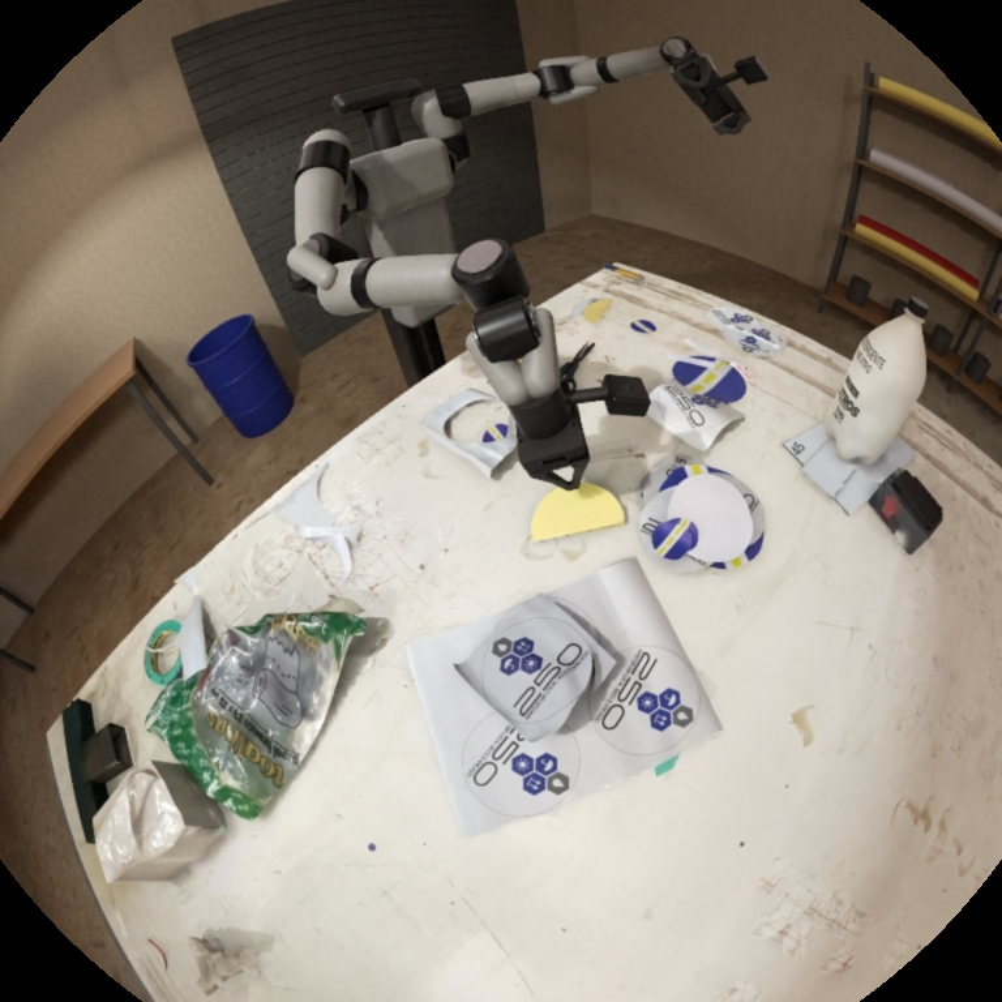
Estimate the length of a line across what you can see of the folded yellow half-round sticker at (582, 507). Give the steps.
Real size ≈ 11.1 cm
Edges: (532, 516), (618, 501)
Size in the image = √((618 - 532)² + (516 - 501)²) = 87 px
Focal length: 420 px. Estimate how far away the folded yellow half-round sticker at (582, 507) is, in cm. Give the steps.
Depth = focal length × real size / size in the image = 420 × 11.1 / 87 = 53.6 cm
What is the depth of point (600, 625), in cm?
45.2
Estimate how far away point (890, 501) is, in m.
0.430
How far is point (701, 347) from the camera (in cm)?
71.8
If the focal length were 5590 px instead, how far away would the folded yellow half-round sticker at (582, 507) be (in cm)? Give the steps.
Depth = focal length × real size / size in the image = 5590 × 11.1 / 87 = 713.2 cm
